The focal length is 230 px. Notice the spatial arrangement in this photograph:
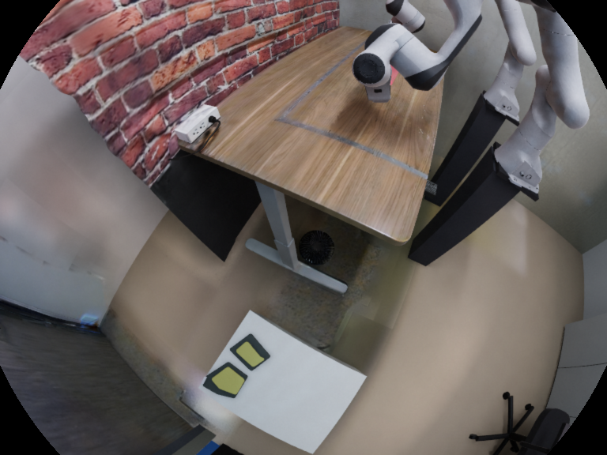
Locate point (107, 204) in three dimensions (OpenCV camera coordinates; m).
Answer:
(-1.173, -0.140, 1.021)

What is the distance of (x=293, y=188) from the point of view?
1.737 feet

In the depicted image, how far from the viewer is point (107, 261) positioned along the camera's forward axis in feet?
3.734

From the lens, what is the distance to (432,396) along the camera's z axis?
94.2cm

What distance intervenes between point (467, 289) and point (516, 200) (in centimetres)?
117.4

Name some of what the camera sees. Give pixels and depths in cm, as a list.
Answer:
- floor fan [320, 250]: 129.3 cm
- white power socket box [197, 123]: 59.8 cm
- white rectangular board [256, 375]: 86.4 cm

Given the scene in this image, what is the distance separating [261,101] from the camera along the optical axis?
701 millimetres

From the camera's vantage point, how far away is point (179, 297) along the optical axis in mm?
1263

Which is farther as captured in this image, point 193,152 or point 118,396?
point 118,396

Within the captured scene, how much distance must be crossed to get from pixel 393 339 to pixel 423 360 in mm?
242

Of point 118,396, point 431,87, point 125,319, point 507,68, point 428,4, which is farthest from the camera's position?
point 125,319

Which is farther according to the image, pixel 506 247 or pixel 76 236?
pixel 506 247

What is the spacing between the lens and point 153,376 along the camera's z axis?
1.023 metres

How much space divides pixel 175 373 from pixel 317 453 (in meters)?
0.956

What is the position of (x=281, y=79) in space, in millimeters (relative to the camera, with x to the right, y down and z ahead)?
(-85, -582, 771)

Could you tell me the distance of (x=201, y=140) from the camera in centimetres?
62.6

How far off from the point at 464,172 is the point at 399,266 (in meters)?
0.718

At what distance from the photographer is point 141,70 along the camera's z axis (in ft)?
1.256
